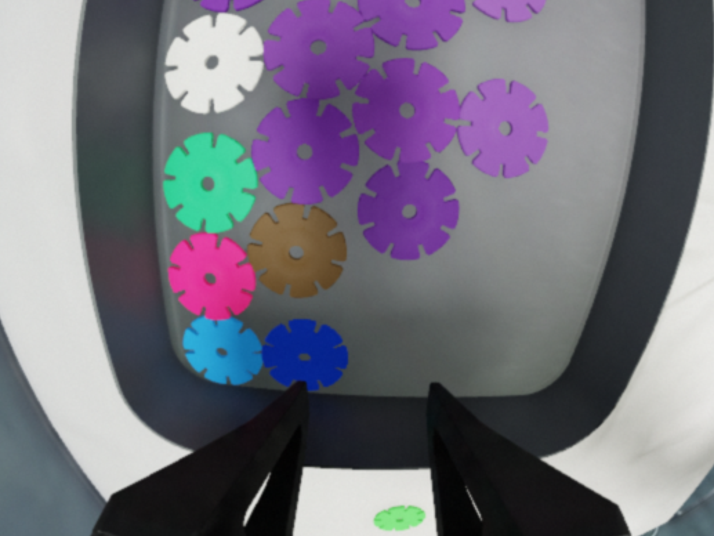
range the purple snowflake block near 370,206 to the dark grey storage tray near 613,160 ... 9.4 centimetres
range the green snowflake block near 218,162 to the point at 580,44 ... 12.9 centimetres
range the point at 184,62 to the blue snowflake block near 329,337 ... 10.6 centimetres
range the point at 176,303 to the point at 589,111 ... 16.6 centimetres
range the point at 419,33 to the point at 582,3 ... 6.5 centimetres
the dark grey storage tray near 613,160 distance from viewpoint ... 10.8 centimetres
